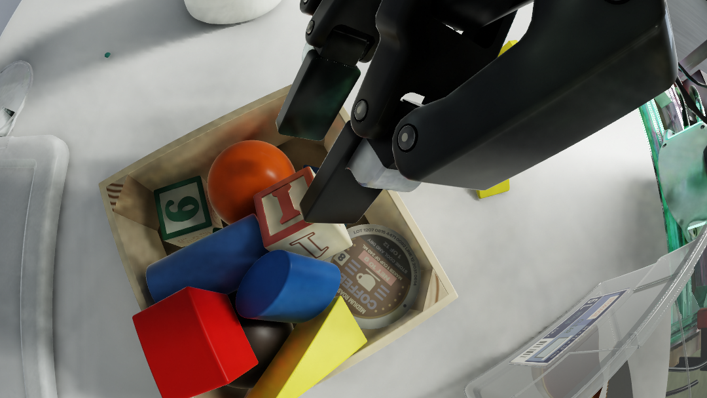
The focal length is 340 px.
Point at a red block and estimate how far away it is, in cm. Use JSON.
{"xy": [192, 347], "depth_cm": 10.5}
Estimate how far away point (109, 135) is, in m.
0.214
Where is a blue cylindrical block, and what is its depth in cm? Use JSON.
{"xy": [302, 286], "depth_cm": 12.6}
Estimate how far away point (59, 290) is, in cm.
17.4
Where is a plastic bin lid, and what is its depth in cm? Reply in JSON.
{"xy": [15, 374], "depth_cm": 13.7}
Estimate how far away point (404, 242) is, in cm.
16.0
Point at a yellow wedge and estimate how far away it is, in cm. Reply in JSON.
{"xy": [302, 368], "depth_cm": 11.5}
